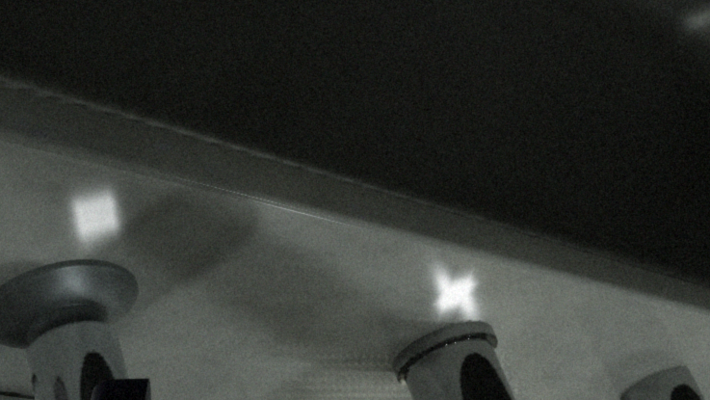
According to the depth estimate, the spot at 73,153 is 12.5 inches from the camera.
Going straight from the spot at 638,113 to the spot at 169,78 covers 16.1 inches.
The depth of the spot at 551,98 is 24.0 inches.
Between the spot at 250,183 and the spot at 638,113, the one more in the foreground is the spot at 250,183.
